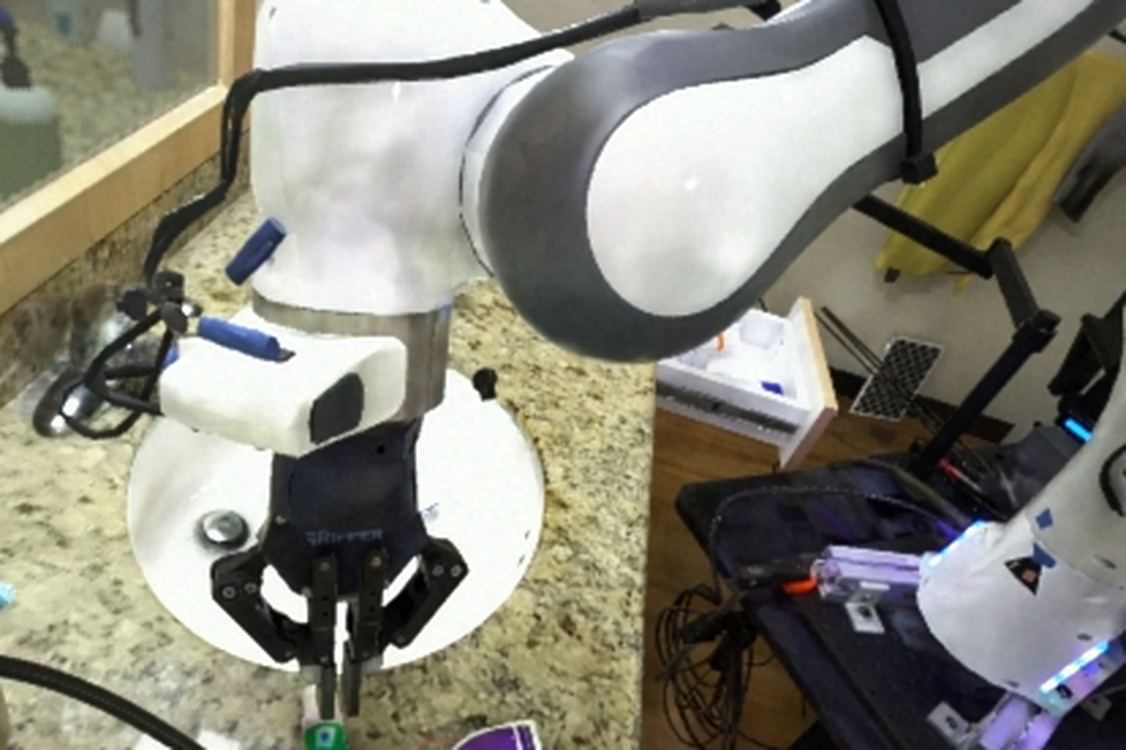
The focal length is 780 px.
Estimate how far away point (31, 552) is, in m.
0.546
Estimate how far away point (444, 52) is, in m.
0.287
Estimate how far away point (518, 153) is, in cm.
23.2
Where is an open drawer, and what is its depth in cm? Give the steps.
Pixel: (689, 392)
Edges: (680, 414), (829, 374)
Size in pixels = sqrt((829 - 680)**2 + (414 - 374)**2) = 154 px
Actual size ~ 20.6 cm
Distance from the camera = focal length * actual size / size in pixels = 780 * 20.6 / 154 = 104.3 cm
